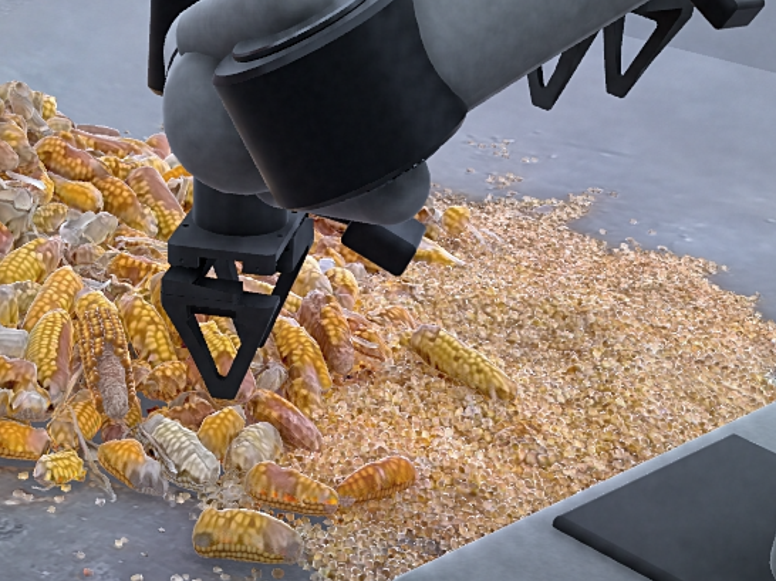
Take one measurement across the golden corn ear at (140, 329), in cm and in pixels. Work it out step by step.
Physical size: about 3.2 cm
Opposite edges: (127, 334), (164, 321)
Size in the image = sqrt((164 - 127)^2 + (334 - 321)^2) = 39 px
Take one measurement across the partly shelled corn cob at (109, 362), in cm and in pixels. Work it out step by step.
Physical size: about 3.7 cm
Opposite edges: (82, 368), (129, 359)
Size in the image = sqrt((129 - 82)^2 + (368 - 359)^2) = 48 px
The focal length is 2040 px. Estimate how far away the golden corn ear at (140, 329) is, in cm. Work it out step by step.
Distance from the camera = focal length * physical size / size in the image = 2040 * 3.2 / 39 = 167.4 cm
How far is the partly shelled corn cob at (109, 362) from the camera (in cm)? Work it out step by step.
Distance from the camera = focal length * physical size / size in the image = 2040 * 3.7 / 48 = 157.2 cm
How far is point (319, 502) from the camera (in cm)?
155.8
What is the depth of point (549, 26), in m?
0.822
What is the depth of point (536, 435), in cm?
170.9
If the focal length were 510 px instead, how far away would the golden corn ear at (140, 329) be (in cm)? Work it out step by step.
Distance from the camera = focal length * physical size / size in the image = 510 * 3.2 / 39 = 41.8 cm
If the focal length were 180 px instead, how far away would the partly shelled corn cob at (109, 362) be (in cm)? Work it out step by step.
Distance from the camera = focal length * physical size / size in the image = 180 * 3.7 / 48 = 13.9 cm
